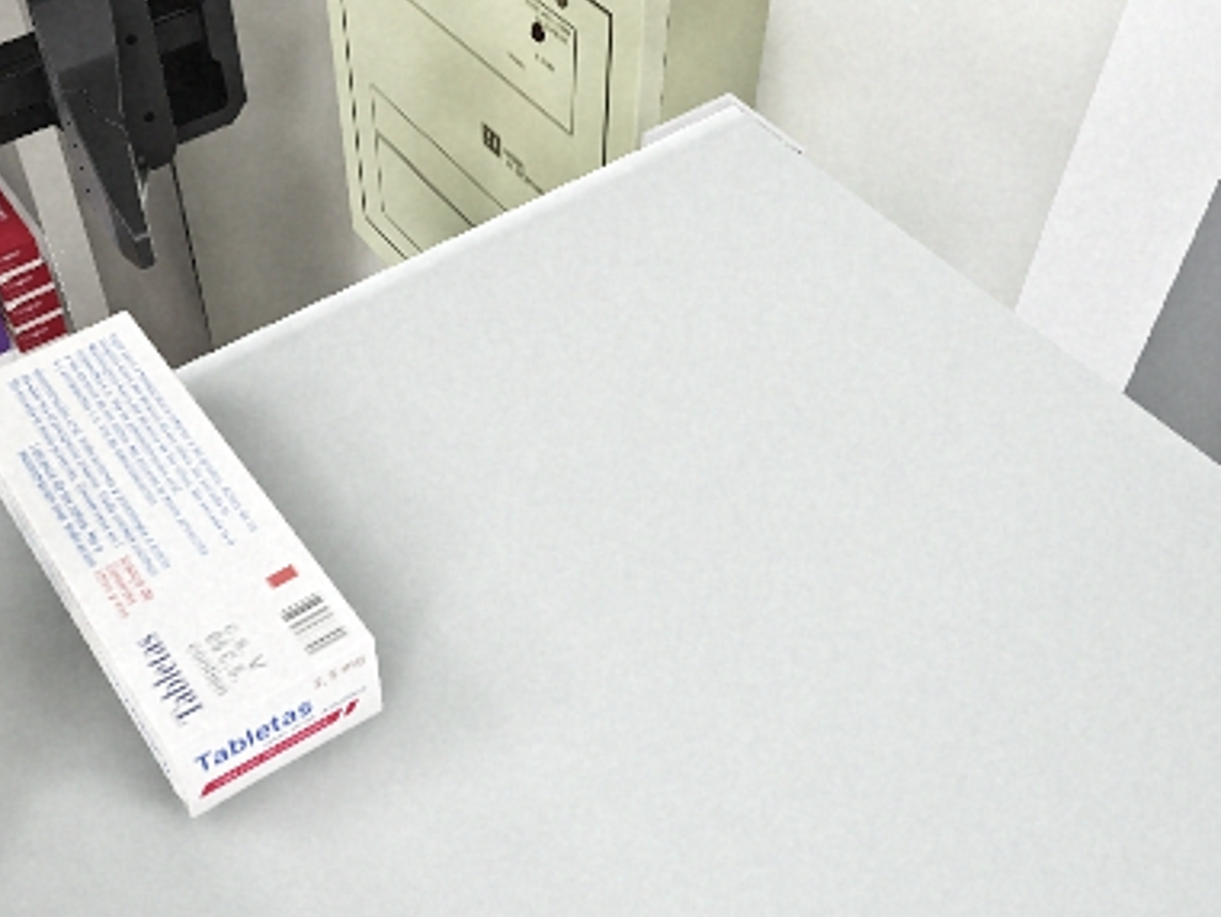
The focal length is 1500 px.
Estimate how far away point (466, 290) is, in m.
0.372
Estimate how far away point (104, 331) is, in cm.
33.3
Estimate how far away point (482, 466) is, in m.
0.335
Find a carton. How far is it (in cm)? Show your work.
Pixel: (219, 565)
Edge pixels: (67, 609), (262, 493)
Span in pixels = √((262 - 67)² + (609 - 493)²) = 227 px
Physical span ≈ 4.6 cm
Depth = focal length × physical span / span in pixels = 1500 × 4.6 / 227 = 30.4 cm
